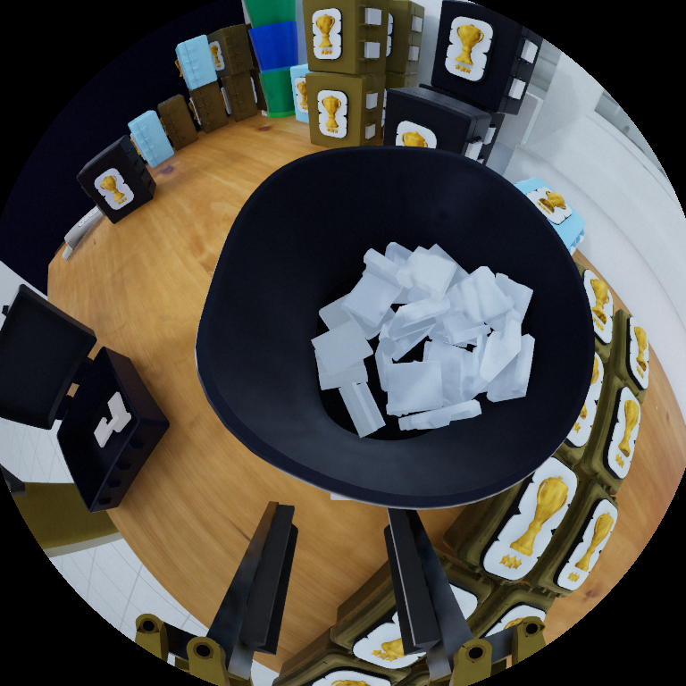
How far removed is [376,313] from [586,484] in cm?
21.1

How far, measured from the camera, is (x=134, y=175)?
8.64 inches

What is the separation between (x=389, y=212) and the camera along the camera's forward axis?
0.094 m

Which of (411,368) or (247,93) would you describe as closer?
(411,368)

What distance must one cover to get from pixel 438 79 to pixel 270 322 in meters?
0.316

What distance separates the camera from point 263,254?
67 mm

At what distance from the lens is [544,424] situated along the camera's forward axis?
0.142ft

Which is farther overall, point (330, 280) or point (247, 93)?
point (247, 93)

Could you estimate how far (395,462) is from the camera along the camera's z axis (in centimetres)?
6.1

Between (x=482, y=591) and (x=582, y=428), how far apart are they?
125 mm

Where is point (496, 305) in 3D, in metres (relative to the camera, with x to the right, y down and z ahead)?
(0.052, -0.013, 0.073)

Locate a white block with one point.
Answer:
[480,296]

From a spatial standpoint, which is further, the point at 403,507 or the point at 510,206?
the point at 510,206

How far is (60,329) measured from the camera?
0.110 meters

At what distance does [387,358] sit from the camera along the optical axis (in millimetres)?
91

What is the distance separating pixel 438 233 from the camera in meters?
0.094

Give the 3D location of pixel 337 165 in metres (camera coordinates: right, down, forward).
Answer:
(-0.002, -0.061, 0.072)

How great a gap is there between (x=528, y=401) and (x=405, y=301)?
7.4 cm
